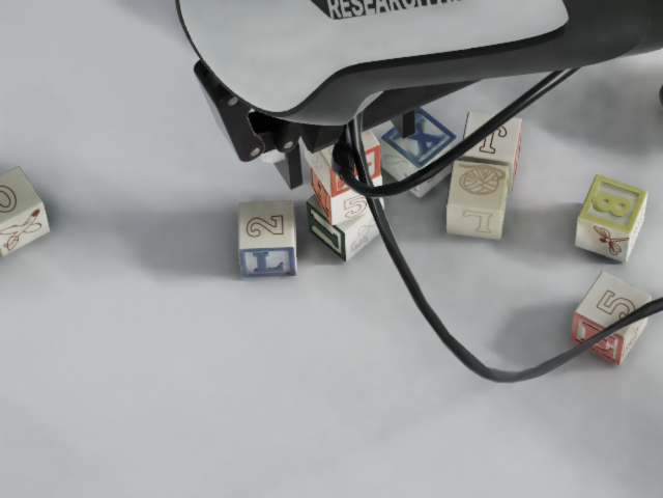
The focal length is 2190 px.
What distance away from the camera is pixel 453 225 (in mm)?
1196

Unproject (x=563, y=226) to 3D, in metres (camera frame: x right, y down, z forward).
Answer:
(0.127, -0.012, 1.206)

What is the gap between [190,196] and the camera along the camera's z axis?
48.19 inches

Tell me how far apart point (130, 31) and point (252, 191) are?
5.32 inches

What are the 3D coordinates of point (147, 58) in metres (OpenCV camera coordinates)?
(-0.107, -0.111, 1.275)

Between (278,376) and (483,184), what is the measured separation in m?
0.152

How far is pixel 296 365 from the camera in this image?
1166 mm

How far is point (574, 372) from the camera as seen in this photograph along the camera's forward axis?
1.158m

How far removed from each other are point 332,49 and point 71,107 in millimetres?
499

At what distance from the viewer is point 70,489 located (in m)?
1.132

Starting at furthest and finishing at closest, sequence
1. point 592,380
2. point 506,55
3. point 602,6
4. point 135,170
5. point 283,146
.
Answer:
1. point 135,170
2. point 592,380
3. point 283,146
4. point 506,55
5. point 602,6

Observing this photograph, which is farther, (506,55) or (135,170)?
(135,170)

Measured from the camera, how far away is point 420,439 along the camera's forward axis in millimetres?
1141

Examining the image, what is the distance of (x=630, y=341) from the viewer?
1.153m

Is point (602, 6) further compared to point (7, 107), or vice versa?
point (7, 107)

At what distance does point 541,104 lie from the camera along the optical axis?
1249mm

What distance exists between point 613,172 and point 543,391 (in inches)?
5.69
